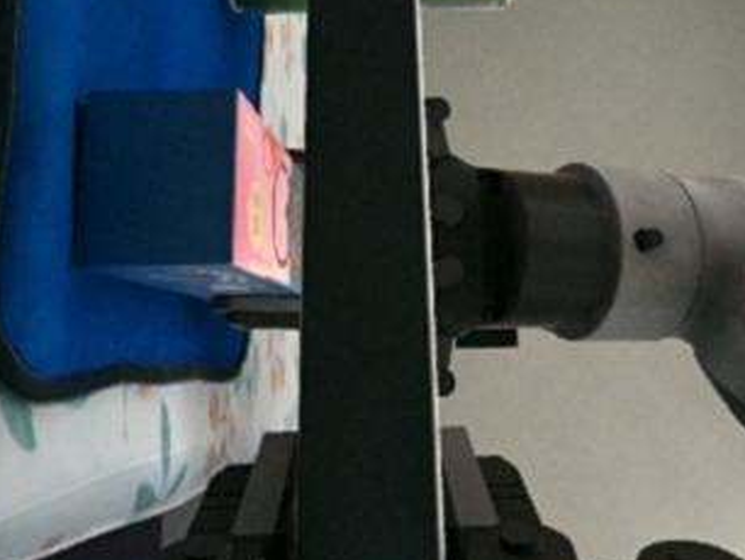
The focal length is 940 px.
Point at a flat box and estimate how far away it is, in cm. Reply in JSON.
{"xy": [388, 337], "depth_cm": 11.8}
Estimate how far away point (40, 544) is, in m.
0.26
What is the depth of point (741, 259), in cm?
45.3
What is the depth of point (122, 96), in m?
0.28
